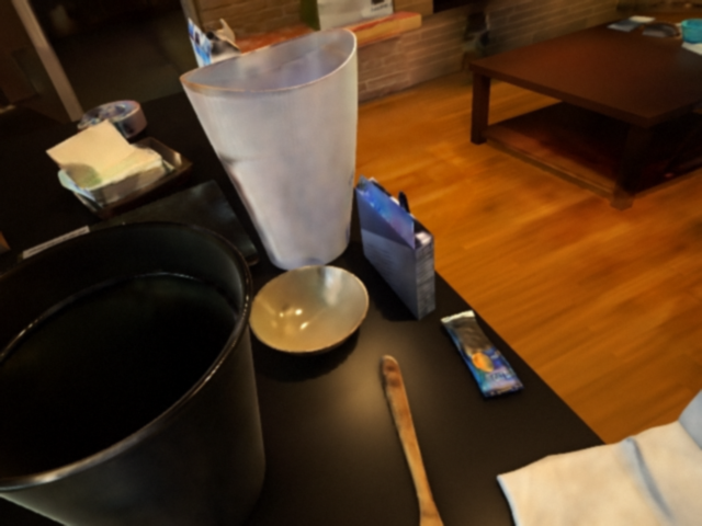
I want to know how far the bowl seen at [324, 292] is from point [386, 510].

~0.328 metres

Tell me the distance between point [558, 460] and the white bin seen at [296, 114].

About 0.510 metres apart.

Compare the depth of the bowl seen at [324, 292] and the white bin seen at [296, 114]; which is closer to the camera?

The white bin.

Estimate the camera's range to the wooden spoon seen at [428, 513].

About 0.519 metres from the camera.

